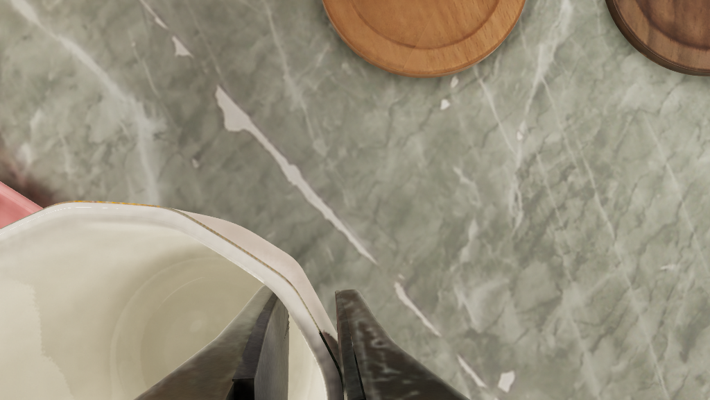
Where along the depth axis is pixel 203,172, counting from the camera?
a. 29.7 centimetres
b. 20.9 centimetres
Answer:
a
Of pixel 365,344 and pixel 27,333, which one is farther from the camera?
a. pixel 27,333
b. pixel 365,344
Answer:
a
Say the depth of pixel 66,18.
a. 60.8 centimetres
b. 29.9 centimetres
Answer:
b
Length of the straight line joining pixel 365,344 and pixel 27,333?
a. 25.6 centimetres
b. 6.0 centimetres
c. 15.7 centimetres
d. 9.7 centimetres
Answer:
d
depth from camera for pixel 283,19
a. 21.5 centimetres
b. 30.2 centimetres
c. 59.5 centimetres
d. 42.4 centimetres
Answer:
b
